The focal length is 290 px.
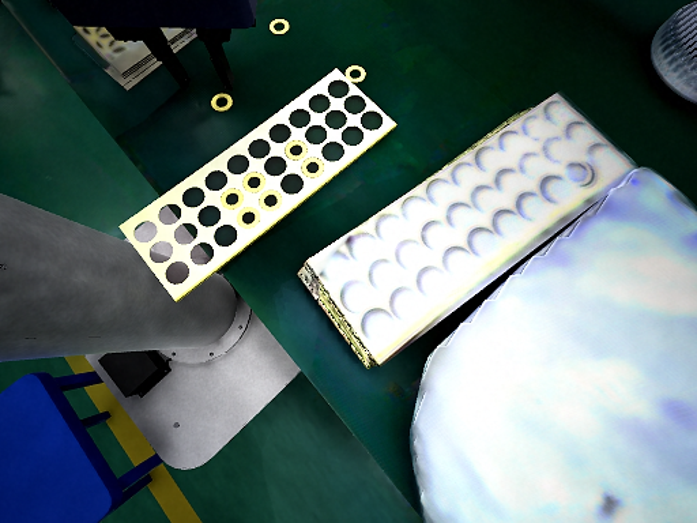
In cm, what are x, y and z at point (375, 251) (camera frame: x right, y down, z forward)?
(2.2, -0.9, 24.1)

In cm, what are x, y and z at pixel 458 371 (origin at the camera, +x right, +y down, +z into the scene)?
(8.4, 8.4, 22.2)

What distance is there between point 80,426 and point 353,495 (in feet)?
2.427

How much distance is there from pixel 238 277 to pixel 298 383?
0.775 m

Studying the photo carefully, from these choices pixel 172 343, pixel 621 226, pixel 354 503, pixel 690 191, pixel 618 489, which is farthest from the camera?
pixel 354 503

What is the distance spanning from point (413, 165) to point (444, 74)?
0.128 m

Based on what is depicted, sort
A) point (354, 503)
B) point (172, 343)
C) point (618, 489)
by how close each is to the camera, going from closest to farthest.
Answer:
1. point (618, 489)
2. point (172, 343)
3. point (354, 503)

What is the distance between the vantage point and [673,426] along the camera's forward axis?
20.7cm

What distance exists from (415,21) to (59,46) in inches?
17.14

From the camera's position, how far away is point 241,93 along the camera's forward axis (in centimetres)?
33.4

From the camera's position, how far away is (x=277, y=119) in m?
0.322

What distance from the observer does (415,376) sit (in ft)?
0.870

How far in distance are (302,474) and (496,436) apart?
0.895 m

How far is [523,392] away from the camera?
218mm

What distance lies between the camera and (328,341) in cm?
27.2

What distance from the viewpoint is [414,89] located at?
1.105 feet

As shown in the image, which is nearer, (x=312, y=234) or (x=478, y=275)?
(x=478, y=275)

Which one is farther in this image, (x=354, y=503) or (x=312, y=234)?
(x=354, y=503)

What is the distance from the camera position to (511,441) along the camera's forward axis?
0.216 metres

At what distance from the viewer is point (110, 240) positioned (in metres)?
0.368

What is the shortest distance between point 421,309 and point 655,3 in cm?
52.2

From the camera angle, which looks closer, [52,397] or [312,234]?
[312,234]

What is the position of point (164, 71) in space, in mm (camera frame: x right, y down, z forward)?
(-217, -224, 340)
